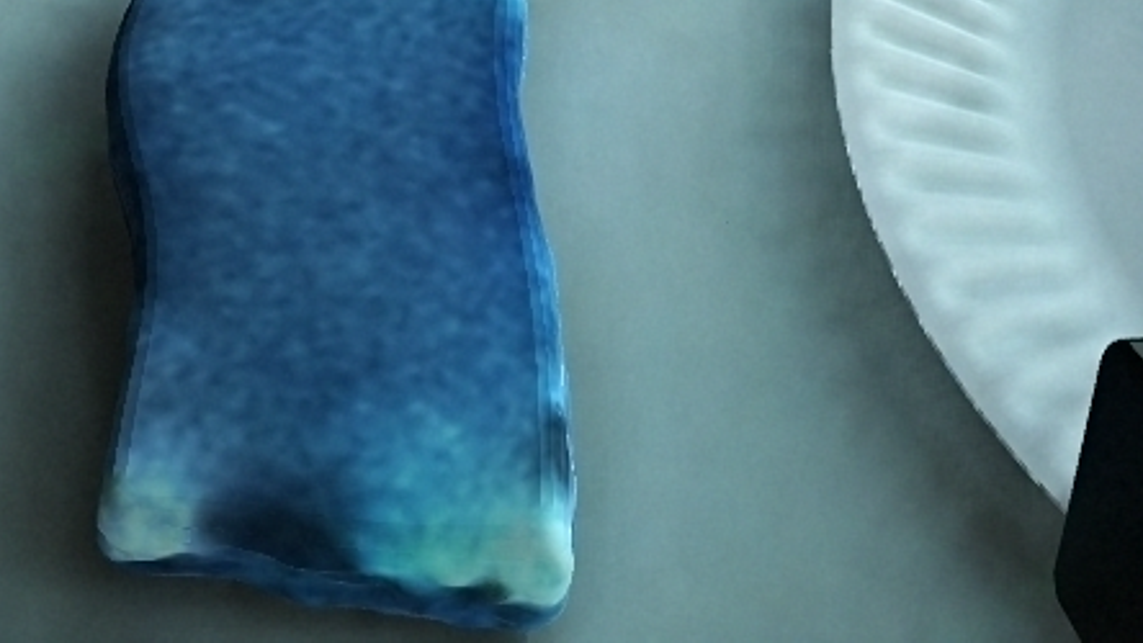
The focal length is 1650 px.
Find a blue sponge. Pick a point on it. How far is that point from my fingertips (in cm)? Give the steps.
Where the fingertips would meet: pixel (433, 367), depth ≈ 12.6 cm
Blue sponge: pixel (330, 435), depth ≈ 21.2 cm
Forward = object depth - fingertip depth = 21.2 - 12.6 = 8.6 cm
Right of the fingertips ≈ -1.1 cm
Down from the fingertips ≈ 1.9 cm
Straight-line distance = √(forward² + right² + down²) = √(8.6² + (-1.1)² + 1.9²) = 8.9 cm
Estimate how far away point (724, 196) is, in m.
0.264
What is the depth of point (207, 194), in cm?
23.7
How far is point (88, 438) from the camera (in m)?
0.237
